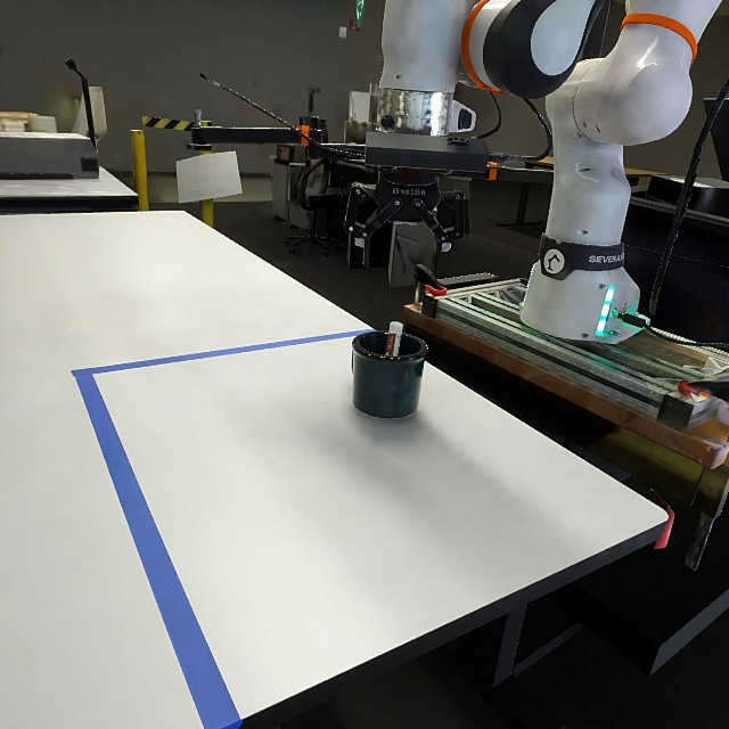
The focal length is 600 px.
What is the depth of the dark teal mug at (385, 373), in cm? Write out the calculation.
Physical span ≈ 9.6 cm
Edges: (352, 372), (422, 376)
Apparent span = √((422 − 352)² + (376 − 372)²) = 70 px
Depth = focal length × physical span / apparent span = 600 × 9.6 / 70 = 82.3 cm
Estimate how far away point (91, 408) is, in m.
0.790
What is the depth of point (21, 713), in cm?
40.6
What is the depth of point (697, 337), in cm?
104.1
